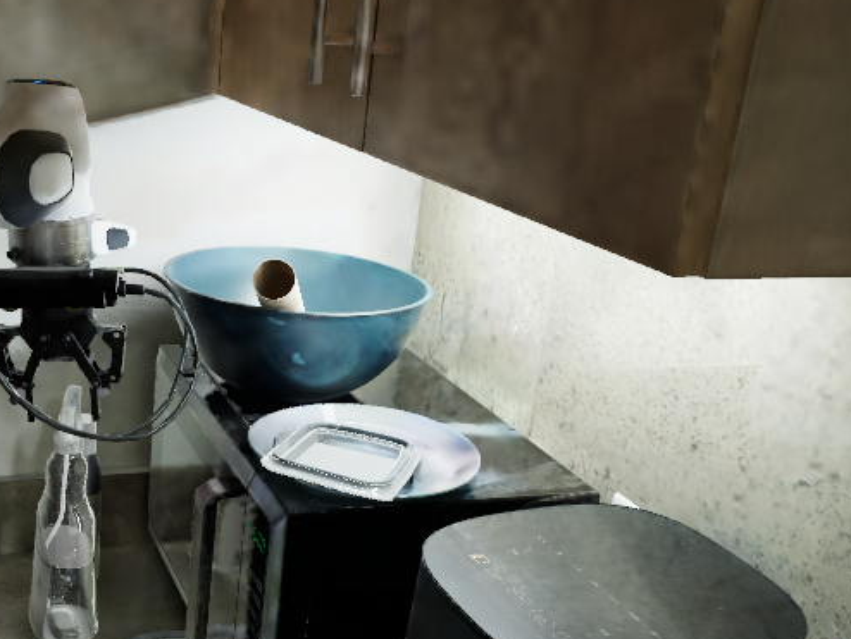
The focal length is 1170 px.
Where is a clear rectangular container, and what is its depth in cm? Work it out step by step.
Position in the image: (291, 457)
Endpoints: (274, 440), (416, 476)
Apparent size = √((416 − 274)² + (476 − 440)²) = 146 px
True size ≈ 13.8 cm
Distance from the camera = focal length × true size ÷ apparent size = 1170 × 13.8 ÷ 146 = 110.6 cm
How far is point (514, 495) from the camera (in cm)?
109.8
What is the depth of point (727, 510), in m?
1.007
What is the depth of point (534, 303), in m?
1.276
